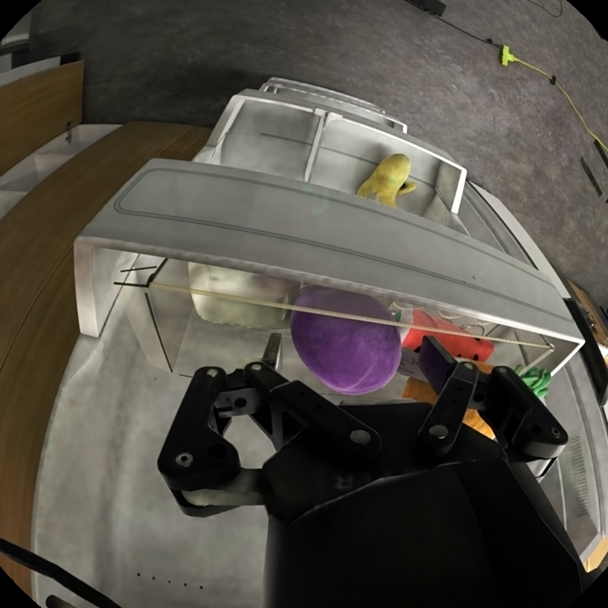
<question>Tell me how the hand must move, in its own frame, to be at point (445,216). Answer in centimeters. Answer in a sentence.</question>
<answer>The hand-frame displacement from the fingertips to point (445,216) is 23.1cm to the right, 8.7cm up and 33.0cm forward.</answer>
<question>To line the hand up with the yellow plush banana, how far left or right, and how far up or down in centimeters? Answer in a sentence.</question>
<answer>The end effector points straight at the yellow plush banana after shifting 10.6cm to the right and 12.7cm up.</answer>
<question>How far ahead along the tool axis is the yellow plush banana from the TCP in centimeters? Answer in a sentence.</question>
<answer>The approach depth from the fingertips to the yellow plush banana is about 31.9cm.</answer>
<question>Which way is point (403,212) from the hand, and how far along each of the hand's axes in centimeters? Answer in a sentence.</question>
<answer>The fingertips will meet point (403,212) after a gripper-frame move of 3.9cm to the right, 8.0cm up and 3.0cm forward.</answer>
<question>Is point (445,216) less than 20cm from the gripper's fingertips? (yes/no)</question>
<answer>no</answer>
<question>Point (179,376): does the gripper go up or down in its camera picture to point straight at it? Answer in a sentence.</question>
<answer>In the wrist camera frame, the gripper points at point (179,376) by going down.</answer>
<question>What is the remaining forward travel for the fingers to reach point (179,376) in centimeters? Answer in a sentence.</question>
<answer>Measured along the approach axis, the fingertips are short of point (179,376) by 4.5cm.</answer>
